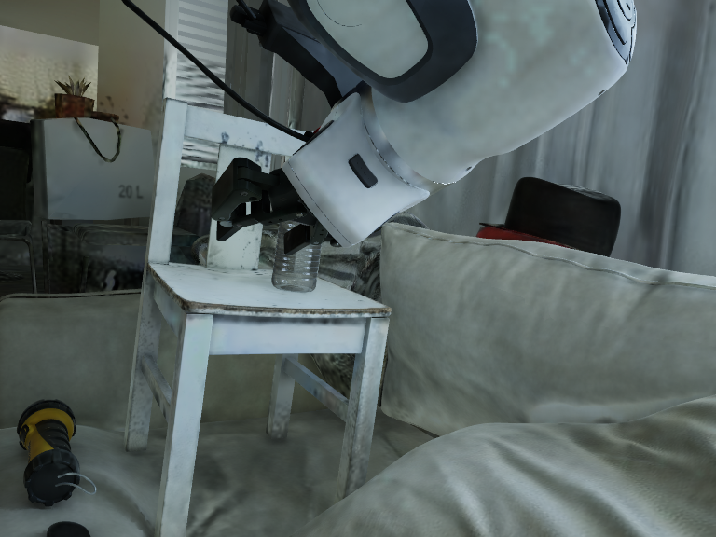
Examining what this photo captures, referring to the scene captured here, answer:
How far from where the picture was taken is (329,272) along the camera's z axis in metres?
1.051

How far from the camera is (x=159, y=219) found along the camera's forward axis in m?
0.811

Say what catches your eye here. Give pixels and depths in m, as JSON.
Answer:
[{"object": "white chair", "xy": [229, 290], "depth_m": 0.704}]

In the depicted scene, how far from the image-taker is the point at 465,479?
0.470 meters

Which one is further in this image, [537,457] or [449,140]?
[537,457]

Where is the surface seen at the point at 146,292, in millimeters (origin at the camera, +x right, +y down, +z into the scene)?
(-313, 35, 817)

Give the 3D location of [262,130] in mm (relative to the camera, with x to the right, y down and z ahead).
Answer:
(-151, -218, 873)

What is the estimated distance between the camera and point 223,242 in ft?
2.862

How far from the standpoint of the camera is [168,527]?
2.029ft

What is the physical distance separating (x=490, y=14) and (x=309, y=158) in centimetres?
11.9

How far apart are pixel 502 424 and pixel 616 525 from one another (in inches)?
10.61

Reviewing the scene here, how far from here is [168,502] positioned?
61.4 cm

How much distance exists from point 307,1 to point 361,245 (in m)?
0.798

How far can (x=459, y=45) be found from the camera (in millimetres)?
258

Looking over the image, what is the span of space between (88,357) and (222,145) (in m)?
0.418

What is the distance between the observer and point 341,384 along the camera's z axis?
103.8 cm

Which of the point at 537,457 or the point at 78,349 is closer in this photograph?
the point at 537,457

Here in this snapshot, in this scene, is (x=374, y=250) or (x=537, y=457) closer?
(x=537, y=457)
